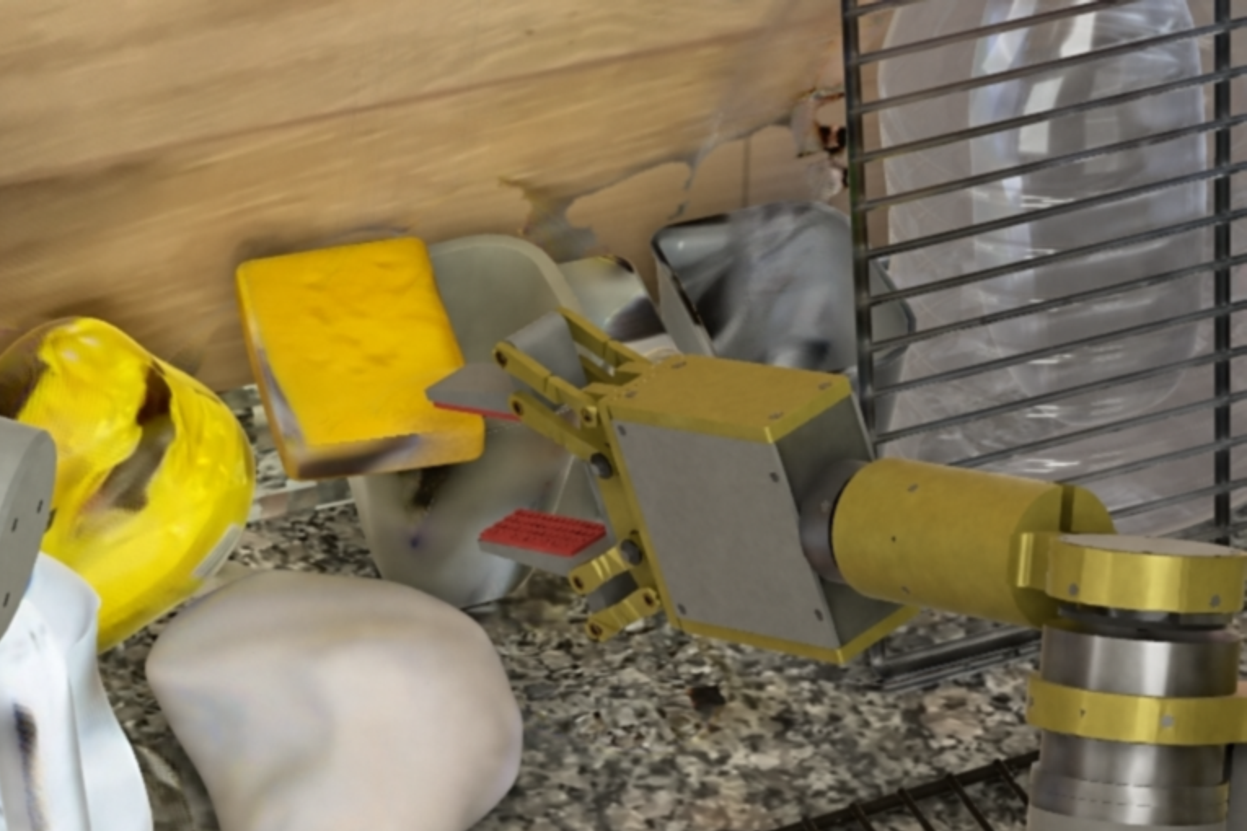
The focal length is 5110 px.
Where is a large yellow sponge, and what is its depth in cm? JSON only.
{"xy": [349, 356], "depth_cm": 194.8}
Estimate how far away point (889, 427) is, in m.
2.017
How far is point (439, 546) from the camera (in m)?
2.001
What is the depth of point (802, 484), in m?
1.725
